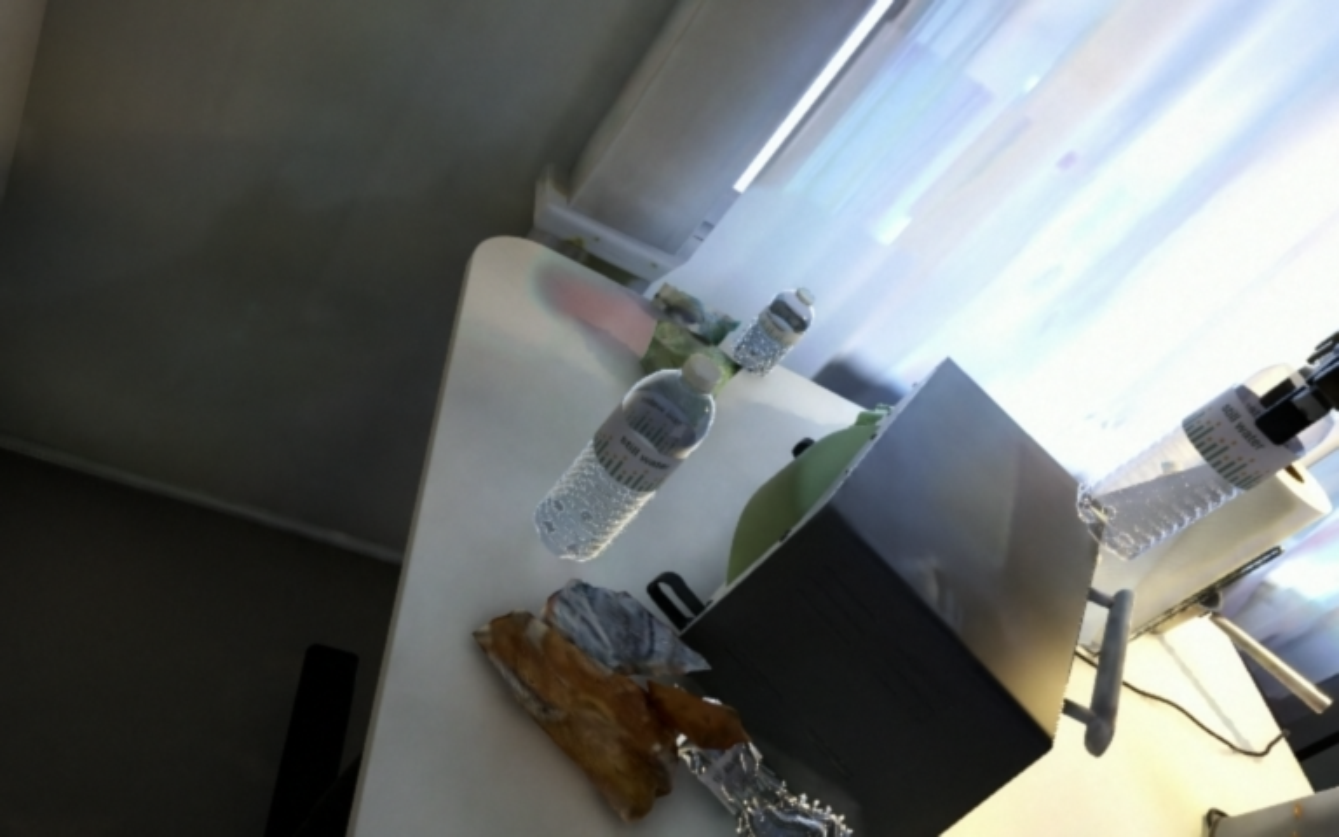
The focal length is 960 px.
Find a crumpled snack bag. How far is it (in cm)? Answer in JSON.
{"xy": [570, 677], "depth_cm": 61.2}
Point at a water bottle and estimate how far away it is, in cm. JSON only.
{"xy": [1175, 478], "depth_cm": 65.8}
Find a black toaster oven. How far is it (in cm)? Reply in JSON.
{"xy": [945, 551], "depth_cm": 65.0}
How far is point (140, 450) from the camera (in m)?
1.363
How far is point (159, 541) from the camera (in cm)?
135.8
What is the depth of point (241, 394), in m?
1.305
